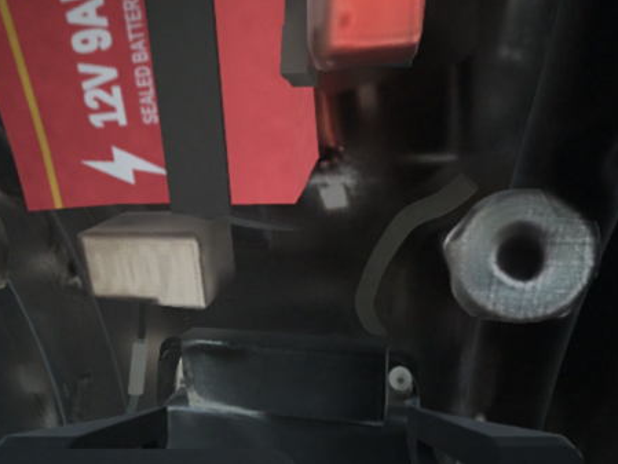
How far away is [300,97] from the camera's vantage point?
15.8 centimetres

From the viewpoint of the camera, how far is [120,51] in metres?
0.15

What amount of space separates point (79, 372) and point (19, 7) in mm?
150

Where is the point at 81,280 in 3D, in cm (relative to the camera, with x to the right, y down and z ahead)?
(-10.1, 2.1, 22.0)

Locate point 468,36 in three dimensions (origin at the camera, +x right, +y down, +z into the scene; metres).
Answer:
(0.050, -0.061, 0.160)

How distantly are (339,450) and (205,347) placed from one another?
74 mm

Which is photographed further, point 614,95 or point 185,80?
point 185,80

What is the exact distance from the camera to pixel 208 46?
0.14 meters

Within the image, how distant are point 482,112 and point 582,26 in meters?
0.07

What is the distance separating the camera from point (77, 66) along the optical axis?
15.2cm

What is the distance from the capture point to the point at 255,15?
13.4 centimetres

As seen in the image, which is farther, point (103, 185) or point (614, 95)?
point (103, 185)

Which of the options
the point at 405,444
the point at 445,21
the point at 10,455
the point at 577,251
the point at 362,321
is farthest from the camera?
the point at 362,321

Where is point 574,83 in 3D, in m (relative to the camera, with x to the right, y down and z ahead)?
(0.059, -0.033, 0.115)

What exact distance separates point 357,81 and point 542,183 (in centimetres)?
7.7

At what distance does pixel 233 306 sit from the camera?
0.27 m

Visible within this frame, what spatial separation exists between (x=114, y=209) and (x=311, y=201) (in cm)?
9.0

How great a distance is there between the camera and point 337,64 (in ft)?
0.43

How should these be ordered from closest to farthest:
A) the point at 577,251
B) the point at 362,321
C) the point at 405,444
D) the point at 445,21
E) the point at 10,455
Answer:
the point at 10,455, the point at 577,251, the point at 445,21, the point at 405,444, the point at 362,321

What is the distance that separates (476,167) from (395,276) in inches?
2.73

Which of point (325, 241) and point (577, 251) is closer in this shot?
point (577, 251)

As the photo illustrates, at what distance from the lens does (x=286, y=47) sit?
0.436 feet

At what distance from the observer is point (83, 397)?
0.737ft
